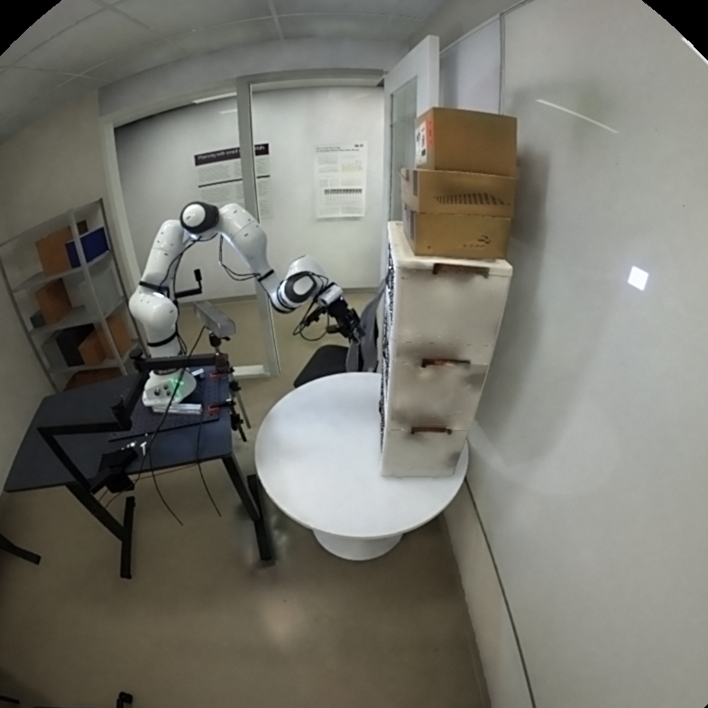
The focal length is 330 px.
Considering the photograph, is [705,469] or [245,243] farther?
[245,243]

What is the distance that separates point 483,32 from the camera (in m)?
0.724

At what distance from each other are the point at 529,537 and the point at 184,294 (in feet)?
5.747

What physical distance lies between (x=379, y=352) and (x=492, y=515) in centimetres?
180.7

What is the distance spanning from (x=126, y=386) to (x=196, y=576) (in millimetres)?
1106

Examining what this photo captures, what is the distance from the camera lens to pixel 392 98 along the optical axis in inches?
63.00

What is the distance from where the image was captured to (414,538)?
1.640 m

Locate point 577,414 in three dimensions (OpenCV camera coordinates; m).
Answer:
(0.536, 0.133, 0.656)

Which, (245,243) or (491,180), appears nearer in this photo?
(491,180)

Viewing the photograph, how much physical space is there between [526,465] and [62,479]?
1.578 m

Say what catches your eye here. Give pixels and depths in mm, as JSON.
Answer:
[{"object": "cardboard box", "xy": [417, 183], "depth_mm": 699}]

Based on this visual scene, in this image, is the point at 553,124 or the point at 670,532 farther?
the point at 553,124

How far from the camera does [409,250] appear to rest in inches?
33.02

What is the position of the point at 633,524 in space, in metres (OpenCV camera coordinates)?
(0.565, 0.324, 0.429)

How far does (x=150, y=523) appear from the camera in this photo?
63.91 inches

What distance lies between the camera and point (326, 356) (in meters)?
2.309

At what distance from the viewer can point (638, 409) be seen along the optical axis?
18.35 inches

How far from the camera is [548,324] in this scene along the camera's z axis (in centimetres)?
77.1
